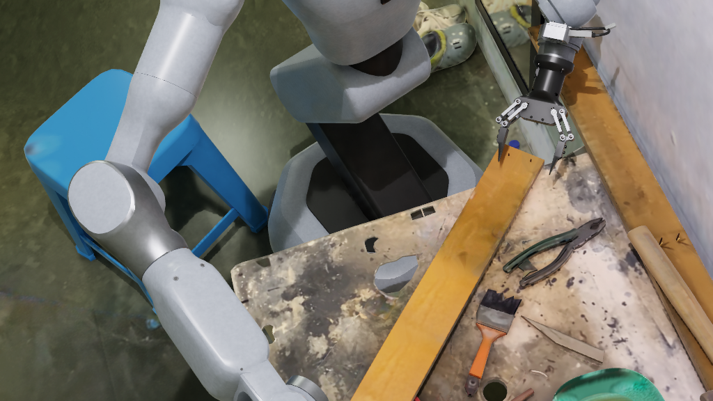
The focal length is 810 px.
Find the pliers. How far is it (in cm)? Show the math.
Pixel: (577, 237)
Edge pixels: (523, 270), (605, 221)
Size in pixels = sqrt((605 - 523)**2 + (270 - 221)**2) = 96 px
Real size ~ 16.5 cm
Distance from the camera = focal length * real size / size in pixels = 810 * 16.5 / 96 = 139.2 cm
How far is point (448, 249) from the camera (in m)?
1.390
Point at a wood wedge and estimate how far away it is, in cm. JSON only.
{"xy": [562, 337], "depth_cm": 130.5}
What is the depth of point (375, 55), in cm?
136.0
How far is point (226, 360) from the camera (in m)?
0.916
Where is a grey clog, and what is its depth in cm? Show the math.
Pixel: (438, 46)
Edge pixels: (446, 27), (456, 64)
Size in pixels = sqrt((456 - 446)**2 + (64 - 27)**2) = 38 px
Real size ~ 11.7 cm
Distance from the camera = focal length * real size / size in pixels = 810 * 11.7 / 38 = 249.4 cm
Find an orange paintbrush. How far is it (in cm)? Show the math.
Pixel: (503, 315)
Edge pixels: (464, 387), (503, 295)
Size in pixels = sqrt((503 - 464)**2 + (387 - 295)**2) = 100 px
Real size ~ 17.1 cm
Distance from the camera = focal length * real size / size in pixels = 810 * 17.1 / 100 = 138.5 cm
